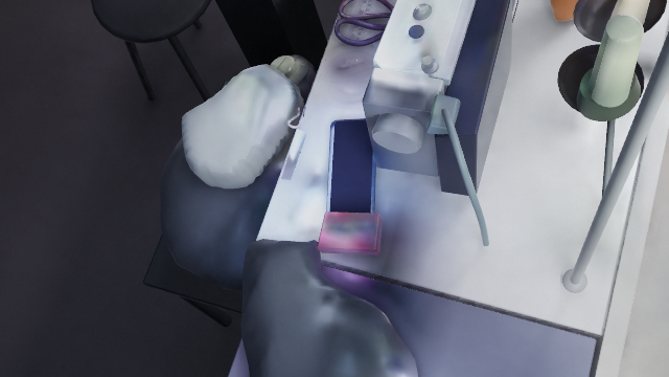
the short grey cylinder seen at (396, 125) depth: 104 cm
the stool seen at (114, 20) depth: 178 cm
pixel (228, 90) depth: 130 cm
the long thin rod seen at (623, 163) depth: 72 cm
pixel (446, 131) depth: 100 cm
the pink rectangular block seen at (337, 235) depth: 118 cm
